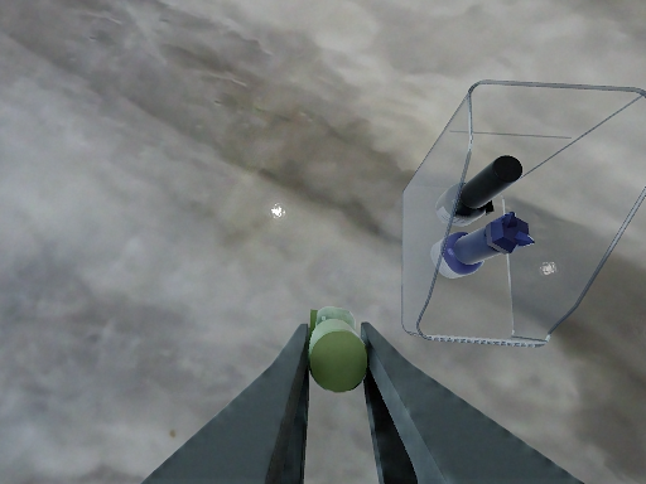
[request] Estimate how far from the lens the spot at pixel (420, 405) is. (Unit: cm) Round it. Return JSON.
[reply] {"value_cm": 6}
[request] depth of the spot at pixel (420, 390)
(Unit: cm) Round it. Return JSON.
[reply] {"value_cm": 6}
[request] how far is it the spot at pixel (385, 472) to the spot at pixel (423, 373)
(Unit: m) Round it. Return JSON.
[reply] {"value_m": 0.03}
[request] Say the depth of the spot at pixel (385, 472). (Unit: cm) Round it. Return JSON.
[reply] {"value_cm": 8}
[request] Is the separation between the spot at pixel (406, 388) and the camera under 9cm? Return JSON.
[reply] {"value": true}
